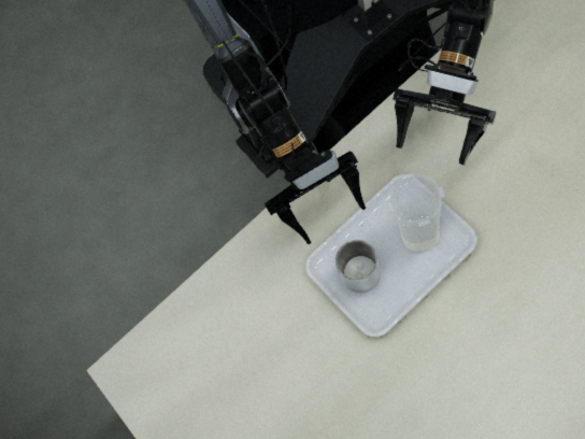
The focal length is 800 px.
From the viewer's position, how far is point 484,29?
1252 millimetres

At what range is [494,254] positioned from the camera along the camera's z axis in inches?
53.85

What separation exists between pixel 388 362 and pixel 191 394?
13.39 inches

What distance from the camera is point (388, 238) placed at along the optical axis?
1.410 meters

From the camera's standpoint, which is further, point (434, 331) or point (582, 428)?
point (434, 331)

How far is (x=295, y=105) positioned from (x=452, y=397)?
1.965ft

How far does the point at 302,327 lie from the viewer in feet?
4.542

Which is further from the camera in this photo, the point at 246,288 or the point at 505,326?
the point at 246,288

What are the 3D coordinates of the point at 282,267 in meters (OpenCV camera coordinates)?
(-0.018, 0.085, 1.430)

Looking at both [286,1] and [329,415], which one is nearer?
[329,415]

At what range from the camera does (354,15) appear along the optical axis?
1545 mm

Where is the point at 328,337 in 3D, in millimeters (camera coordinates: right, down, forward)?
(61, 201, 1370)

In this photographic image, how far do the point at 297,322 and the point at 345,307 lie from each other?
8.9cm

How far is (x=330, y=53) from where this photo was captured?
1528 millimetres

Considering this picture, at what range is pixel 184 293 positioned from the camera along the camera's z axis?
4.745ft

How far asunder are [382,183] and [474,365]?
361 mm

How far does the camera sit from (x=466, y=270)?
53.81 inches
